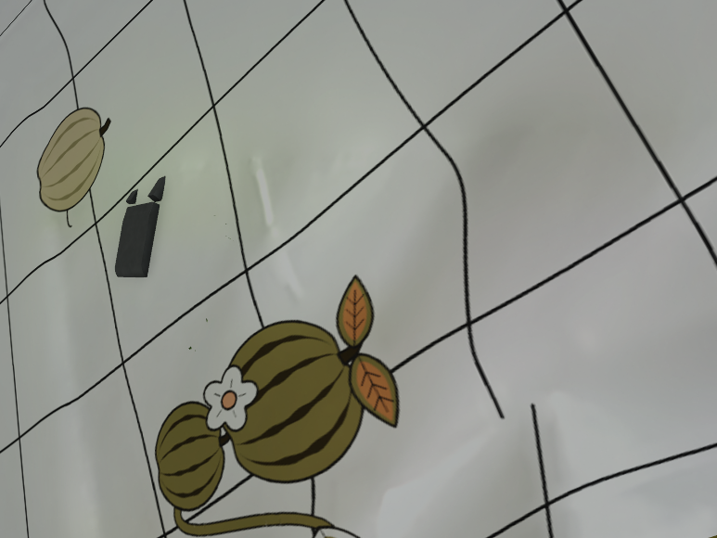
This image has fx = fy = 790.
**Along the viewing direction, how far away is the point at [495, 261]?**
40.6 cm

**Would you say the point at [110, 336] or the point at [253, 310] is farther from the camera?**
the point at [110, 336]

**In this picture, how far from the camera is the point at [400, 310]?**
42.0 cm

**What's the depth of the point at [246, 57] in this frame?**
51.6 cm

